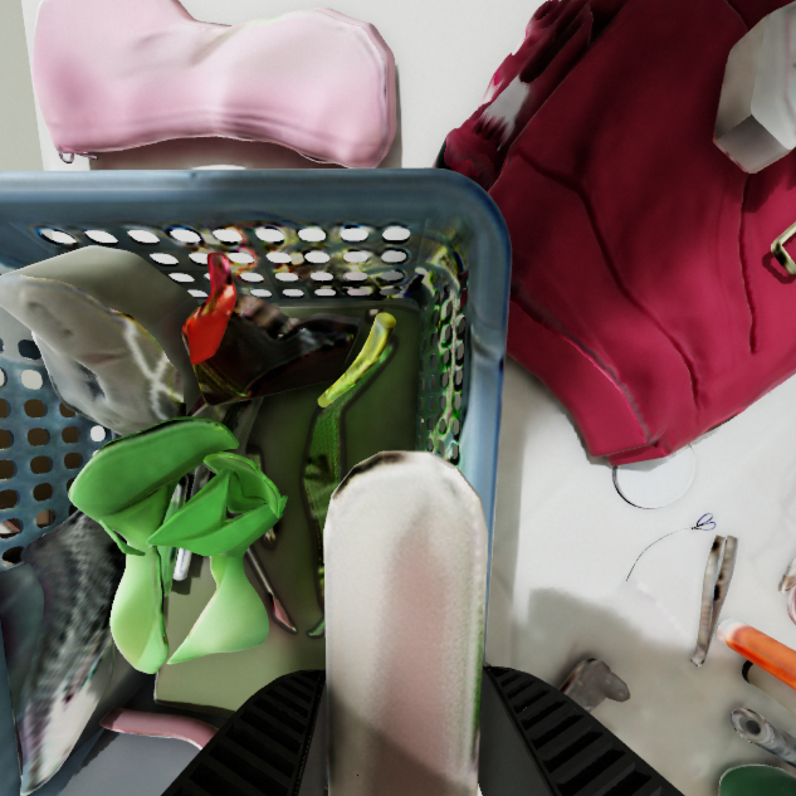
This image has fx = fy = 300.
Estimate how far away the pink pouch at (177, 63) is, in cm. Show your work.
Real span ≈ 17.7 cm
Edges: (31, 61), (394, 68)
Apparent span = √((394 − 31)² + (68 − 61)²) = 363 px
Depth = focal length × real span ÷ apparent span = 300 × 17.7 ÷ 363 = 14.6 cm
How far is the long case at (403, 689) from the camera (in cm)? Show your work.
Real span ≈ 3.2 cm
Edges: (327, 689), (481, 689)
Apparent span = 481 − 327 = 154 px
Depth = focal length × real span ÷ apparent span = 300 × 3.2 ÷ 154 = 6.2 cm
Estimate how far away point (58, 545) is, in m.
0.144
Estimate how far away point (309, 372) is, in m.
0.145
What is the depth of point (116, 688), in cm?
17.9
